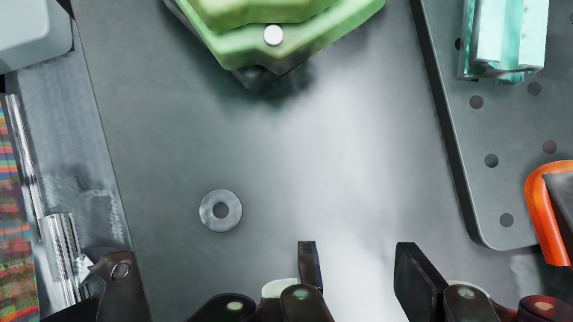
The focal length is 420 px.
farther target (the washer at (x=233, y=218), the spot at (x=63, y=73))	The spot at (x=63, y=73)
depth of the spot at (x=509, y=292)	19 cm
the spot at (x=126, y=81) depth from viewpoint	19 cm
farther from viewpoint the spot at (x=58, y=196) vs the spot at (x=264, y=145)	The spot at (x=58, y=196)
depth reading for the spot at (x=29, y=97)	104 cm
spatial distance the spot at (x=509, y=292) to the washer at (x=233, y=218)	13 cm
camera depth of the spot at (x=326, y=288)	19 cm
